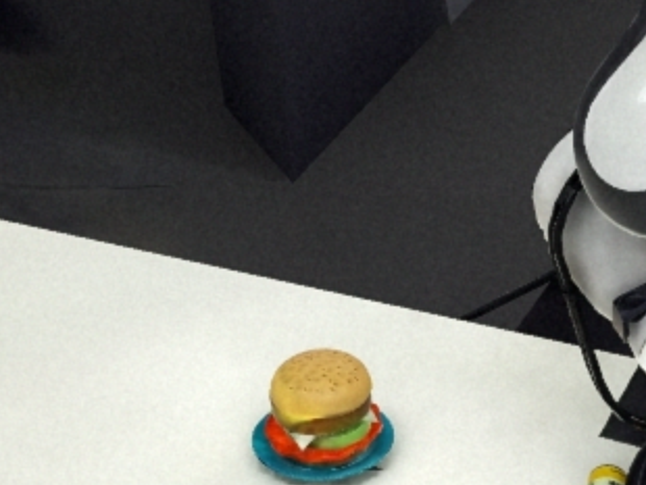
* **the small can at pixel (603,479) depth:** 101.4 cm
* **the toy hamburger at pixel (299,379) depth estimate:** 105.2 cm
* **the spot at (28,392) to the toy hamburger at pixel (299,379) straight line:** 23.1 cm
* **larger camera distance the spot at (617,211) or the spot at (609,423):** the spot at (609,423)
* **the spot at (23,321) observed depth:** 125.2 cm
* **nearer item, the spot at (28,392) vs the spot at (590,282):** the spot at (590,282)
